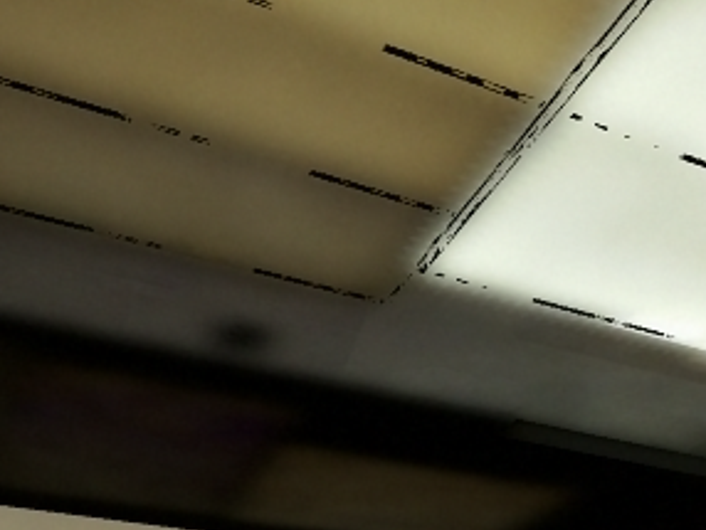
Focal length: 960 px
For pixel <203, 228> versus pixel <327, 501>, closer to the camera is pixel <203, 228>.
For pixel <418, 255> versus pixel <623, 371>, closer to the camera is pixel <418, 255>.
For pixel <433, 509> versus pixel <680, 348>, closer to the camera is pixel <680, 348>.
